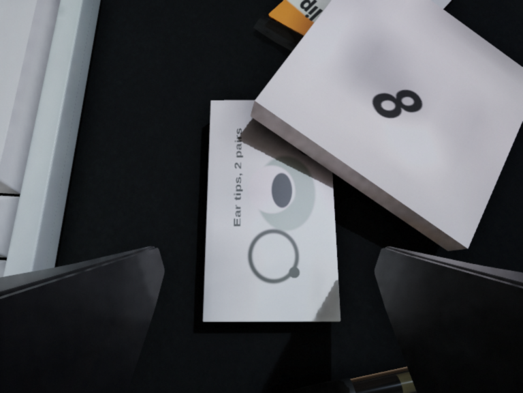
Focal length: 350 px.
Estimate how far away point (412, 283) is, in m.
0.084
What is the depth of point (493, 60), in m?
0.146
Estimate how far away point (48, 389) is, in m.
0.054
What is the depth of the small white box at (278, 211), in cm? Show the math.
True size ≈ 4.9 cm
Opposite edges: (206, 211), (334, 211)
Size in the image = 334 − 206 = 128 px
Depth = focal length × true size / size in the image = 350 × 4.9 / 128 = 13.4 cm
